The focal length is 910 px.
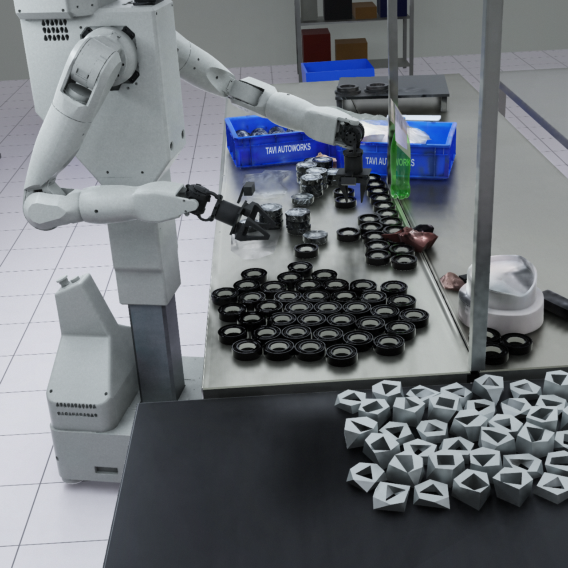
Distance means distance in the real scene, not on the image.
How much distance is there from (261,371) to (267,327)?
17.5 cm

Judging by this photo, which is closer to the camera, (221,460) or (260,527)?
(260,527)

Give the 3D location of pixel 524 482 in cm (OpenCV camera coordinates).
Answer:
(43.1, 35.5, 162.7)

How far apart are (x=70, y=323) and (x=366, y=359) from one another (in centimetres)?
121.1

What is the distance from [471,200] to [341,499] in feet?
5.18

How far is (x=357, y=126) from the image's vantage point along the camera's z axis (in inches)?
108.99

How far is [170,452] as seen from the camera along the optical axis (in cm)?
182.4

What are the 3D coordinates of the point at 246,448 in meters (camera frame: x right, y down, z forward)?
(-0.074, 0.330, 1.823)

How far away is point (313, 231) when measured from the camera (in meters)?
2.76

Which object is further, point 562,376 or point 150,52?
point 150,52

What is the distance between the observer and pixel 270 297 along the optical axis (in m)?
2.39

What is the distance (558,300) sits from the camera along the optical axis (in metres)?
2.24

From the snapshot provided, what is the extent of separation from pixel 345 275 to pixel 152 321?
2.256 feet

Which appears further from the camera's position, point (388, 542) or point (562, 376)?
point (562, 376)

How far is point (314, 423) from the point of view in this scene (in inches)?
74.49

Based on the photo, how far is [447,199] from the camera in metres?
3.02

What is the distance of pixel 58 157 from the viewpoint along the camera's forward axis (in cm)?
241.9
